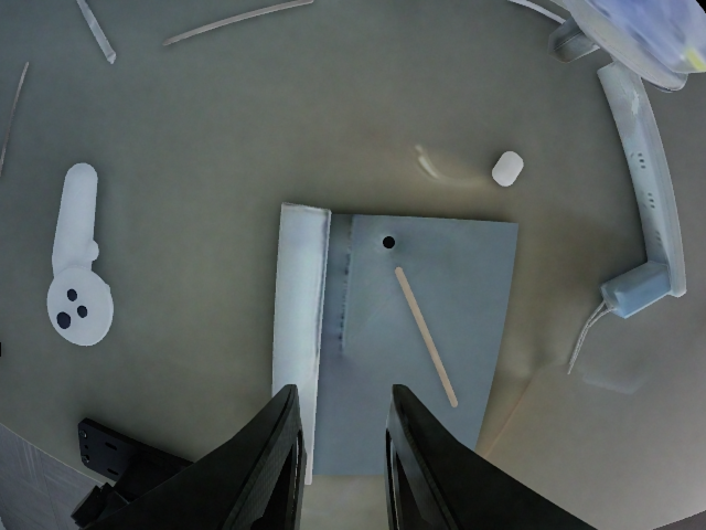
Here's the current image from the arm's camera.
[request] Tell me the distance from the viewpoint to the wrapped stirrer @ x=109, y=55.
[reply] 0.249 m
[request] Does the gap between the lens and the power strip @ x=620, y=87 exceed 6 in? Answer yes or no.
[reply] yes
